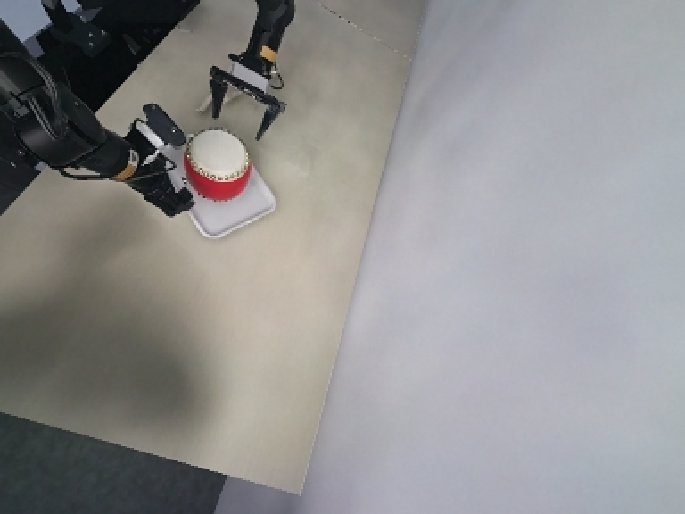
closer to viewer the spot at (x=72, y=27) vs the spot at (x=9, y=243): The spot at (x=9, y=243)
distance from camera to the spot at (x=257, y=325): 54 centimetres
which nearer the spot at (x=33, y=279) vs the spot at (x=24, y=422): The spot at (x=33, y=279)
the red drum at (x=216, y=152) depth value: 51 centimetres
